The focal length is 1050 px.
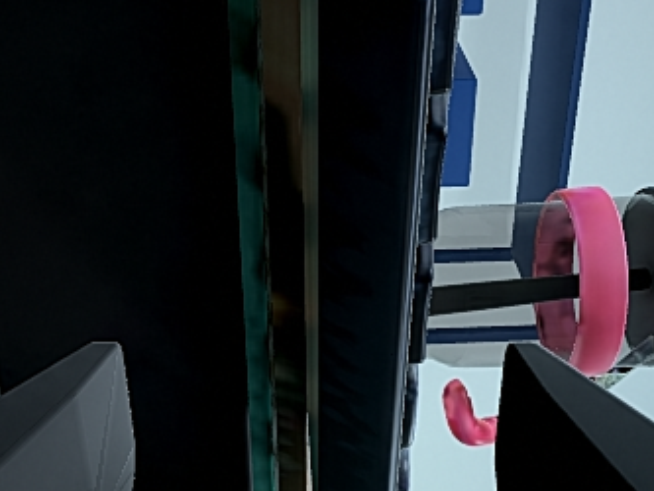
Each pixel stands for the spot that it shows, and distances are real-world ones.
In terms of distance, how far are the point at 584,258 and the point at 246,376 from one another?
32.5 centimetres

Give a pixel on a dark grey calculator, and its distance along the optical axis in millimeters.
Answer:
[364, 103], 112 millimeters

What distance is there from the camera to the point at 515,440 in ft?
0.294

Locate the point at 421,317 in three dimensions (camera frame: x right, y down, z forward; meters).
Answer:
(0.013, 0.010, 0.141)

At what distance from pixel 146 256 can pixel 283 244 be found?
0.083 ft

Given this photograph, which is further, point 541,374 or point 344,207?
point 344,207

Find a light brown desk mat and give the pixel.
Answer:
[283, 228]

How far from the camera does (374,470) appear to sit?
0.483 feet

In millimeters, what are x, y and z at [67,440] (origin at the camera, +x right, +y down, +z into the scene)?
(-19, 14, 77)

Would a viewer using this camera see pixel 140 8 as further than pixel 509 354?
Yes

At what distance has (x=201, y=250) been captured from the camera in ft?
0.538

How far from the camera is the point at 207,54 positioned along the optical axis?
0.149 metres

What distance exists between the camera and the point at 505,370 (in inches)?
3.74

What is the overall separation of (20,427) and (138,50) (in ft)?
0.287

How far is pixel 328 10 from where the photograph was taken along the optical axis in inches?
4.23

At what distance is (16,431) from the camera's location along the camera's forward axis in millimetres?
69

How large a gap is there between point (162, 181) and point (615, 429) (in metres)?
0.101

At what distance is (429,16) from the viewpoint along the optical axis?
0.106 meters
